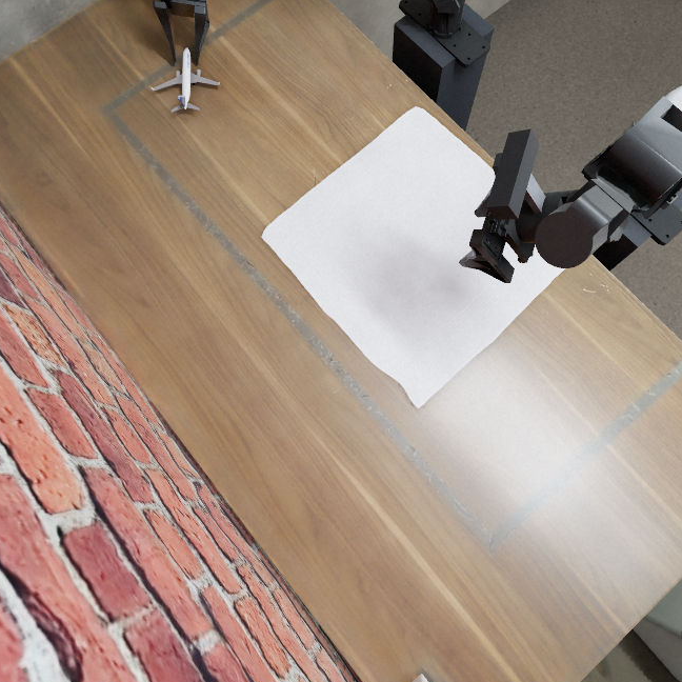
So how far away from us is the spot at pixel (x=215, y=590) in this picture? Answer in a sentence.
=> I'd say 22.3 in.
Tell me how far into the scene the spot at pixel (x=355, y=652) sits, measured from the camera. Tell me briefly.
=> Looks like 29.6 in.
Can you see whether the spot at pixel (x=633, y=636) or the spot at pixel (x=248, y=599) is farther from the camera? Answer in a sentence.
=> It's the spot at pixel (x=633, y=636).
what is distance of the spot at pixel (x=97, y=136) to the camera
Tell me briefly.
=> 39.1 in, roughly.
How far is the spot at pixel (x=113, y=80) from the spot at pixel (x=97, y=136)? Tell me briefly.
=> ~4.9 in
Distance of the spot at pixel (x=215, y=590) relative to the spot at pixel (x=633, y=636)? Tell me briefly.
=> About 58.9 in, straight-line.
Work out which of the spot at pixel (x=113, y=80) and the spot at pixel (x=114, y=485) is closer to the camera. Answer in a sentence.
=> Pretty sure it's the spot at pixel (x=114, y=485).
